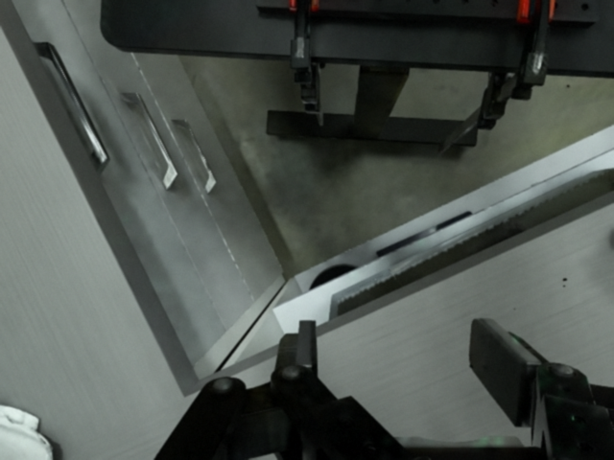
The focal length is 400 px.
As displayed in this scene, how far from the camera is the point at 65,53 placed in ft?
1.771

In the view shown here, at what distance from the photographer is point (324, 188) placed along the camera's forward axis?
1272mm

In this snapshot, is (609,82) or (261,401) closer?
(261,401)

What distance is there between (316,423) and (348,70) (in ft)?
4.213

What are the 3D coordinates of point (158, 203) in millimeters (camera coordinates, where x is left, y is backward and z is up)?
(219, -597, 39)

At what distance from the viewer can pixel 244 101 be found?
1.281 meters

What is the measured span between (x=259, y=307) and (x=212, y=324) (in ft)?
0.809

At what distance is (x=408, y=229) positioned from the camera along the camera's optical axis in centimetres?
112.5

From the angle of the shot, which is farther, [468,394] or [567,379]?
[468,394]

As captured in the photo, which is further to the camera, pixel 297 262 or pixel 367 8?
pixel 297 262

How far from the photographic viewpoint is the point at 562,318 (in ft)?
1.113

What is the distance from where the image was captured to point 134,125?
644 mm

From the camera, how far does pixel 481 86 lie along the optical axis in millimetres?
1216

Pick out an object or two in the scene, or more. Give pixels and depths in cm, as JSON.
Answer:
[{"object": "drawer", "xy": [200, 236], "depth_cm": 69.3}]

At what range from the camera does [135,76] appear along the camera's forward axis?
0.758m

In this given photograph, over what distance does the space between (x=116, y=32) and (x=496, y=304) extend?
44.3cm

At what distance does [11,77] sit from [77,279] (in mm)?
195

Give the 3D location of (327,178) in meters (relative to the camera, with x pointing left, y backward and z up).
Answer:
(-0.065, -1.270, 0.161)
